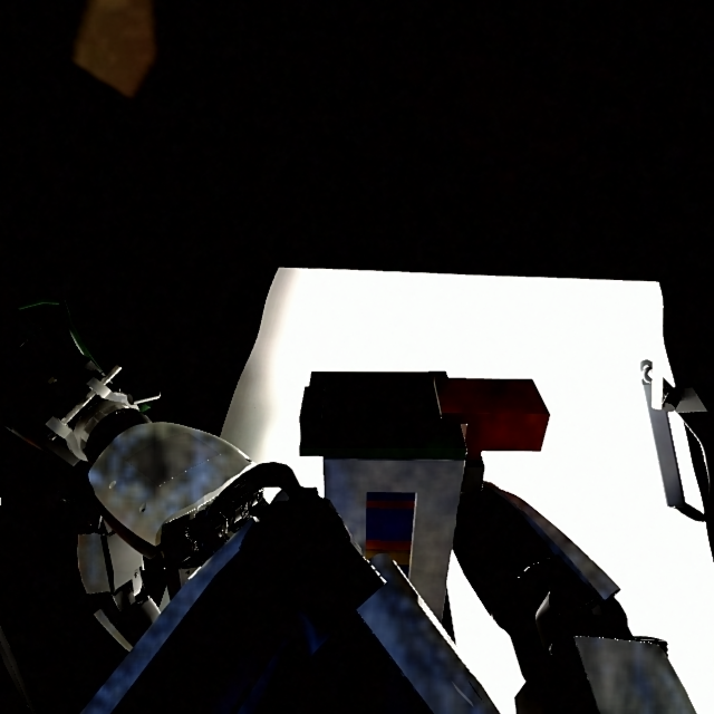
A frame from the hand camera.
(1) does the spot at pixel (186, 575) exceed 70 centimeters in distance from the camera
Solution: No.
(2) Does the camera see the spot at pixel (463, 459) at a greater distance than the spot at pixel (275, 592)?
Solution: Yes.
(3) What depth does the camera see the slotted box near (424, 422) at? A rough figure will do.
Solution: 15 centimeters.
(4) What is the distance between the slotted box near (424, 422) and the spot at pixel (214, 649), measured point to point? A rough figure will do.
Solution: 8 centimeters.
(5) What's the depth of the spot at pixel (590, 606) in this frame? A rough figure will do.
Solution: 13 centimeters.
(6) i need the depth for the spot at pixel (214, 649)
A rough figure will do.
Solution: 8 centimeters.
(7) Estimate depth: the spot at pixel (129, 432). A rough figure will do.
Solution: 36 centimeters.
